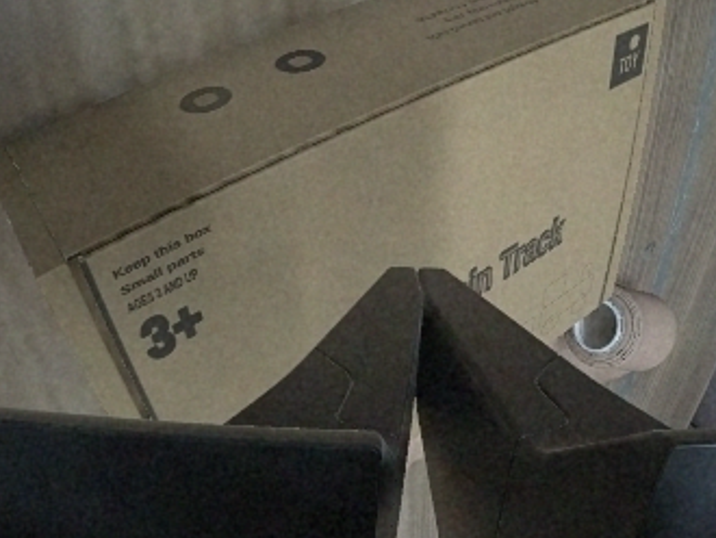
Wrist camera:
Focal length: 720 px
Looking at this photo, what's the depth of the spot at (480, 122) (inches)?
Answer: 8 inches
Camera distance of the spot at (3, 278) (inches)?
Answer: 8 inches
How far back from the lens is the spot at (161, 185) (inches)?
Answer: 6 inches
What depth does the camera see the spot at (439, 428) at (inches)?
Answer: 3 inches
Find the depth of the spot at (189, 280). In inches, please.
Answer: 6 inches
